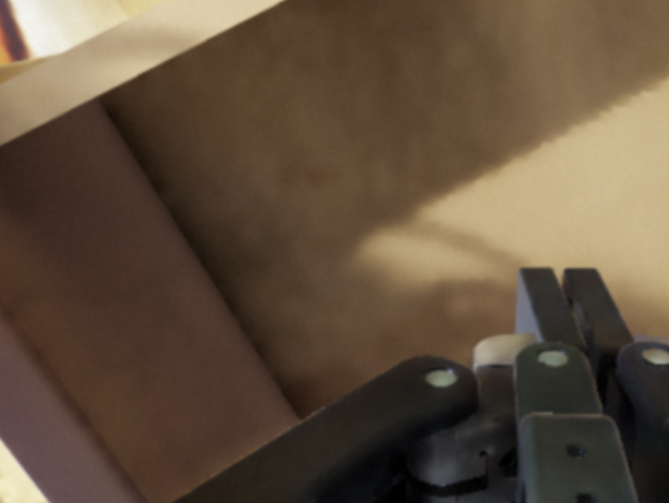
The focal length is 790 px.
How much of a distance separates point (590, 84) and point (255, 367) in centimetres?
17.3

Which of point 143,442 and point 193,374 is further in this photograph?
point 193,374

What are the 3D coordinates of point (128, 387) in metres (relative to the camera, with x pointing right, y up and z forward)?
(-0.046, -0.030, 0.186)

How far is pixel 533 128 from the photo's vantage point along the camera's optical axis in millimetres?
311

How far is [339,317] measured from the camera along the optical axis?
0.327 m

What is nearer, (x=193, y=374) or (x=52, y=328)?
(x=52, y=328)

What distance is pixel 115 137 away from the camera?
0.948ft

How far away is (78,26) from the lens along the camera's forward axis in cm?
104.9

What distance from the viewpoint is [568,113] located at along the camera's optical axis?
1.018 ft

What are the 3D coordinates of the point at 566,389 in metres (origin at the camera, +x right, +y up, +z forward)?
(0.034, -0.020, 0.114)

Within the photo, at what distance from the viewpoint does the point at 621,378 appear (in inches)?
4.74

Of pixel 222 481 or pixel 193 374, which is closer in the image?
pixel 222 481

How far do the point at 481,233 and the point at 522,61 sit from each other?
71 mm

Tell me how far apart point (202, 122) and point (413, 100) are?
0.080 m

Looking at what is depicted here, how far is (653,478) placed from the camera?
0.108 metres

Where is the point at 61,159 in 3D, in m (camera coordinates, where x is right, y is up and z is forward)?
(-0.073, 0.025, 0.222)

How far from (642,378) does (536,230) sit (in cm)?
21.4

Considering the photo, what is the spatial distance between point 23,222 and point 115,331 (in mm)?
34

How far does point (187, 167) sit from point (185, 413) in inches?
4.62

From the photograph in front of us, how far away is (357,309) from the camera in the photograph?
1.073 feet

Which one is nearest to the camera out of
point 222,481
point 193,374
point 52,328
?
point 222,481

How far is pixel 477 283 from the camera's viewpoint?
0.329 meters

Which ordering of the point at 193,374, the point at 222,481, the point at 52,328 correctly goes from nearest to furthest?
the point at 222,481
the point at 52,328
the point at 193,374
